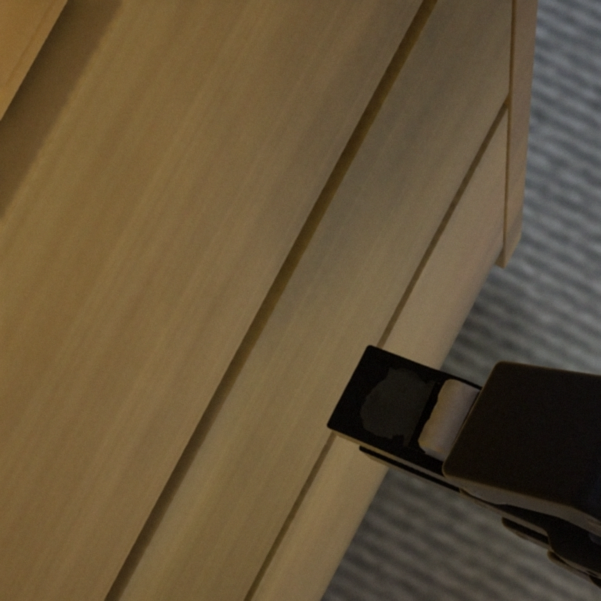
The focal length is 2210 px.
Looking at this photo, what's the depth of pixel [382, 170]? 0.581 m
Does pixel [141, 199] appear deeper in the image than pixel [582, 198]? No
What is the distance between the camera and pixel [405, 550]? 1.047 m
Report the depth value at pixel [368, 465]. 0.878 m
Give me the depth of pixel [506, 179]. 0.872 m
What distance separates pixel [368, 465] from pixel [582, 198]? 0.256 m
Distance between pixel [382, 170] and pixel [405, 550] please 0.491 m
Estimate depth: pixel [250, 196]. 0.447 m
